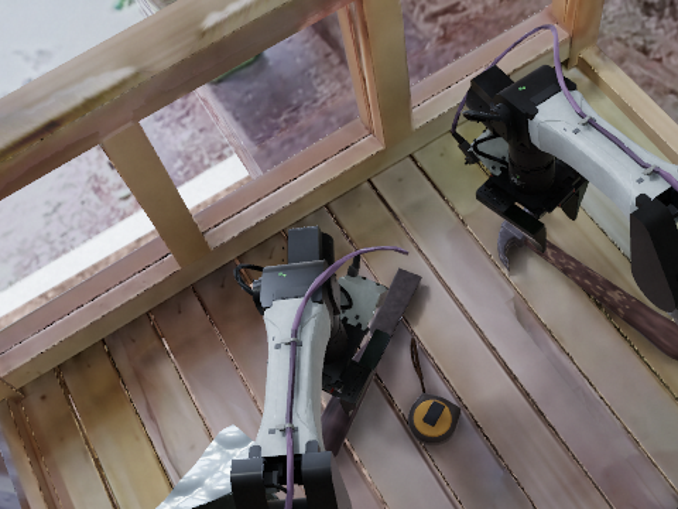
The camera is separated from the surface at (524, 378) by 116.7 cm.
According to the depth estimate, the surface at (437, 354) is 120.2 cm from the camera.
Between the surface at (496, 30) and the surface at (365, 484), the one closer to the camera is the surface at (365, 484).
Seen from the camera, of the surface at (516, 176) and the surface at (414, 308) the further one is the surface at (414, 308).
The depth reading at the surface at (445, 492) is 111.2 cm.
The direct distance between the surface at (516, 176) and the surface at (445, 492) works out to 42.1 cm.
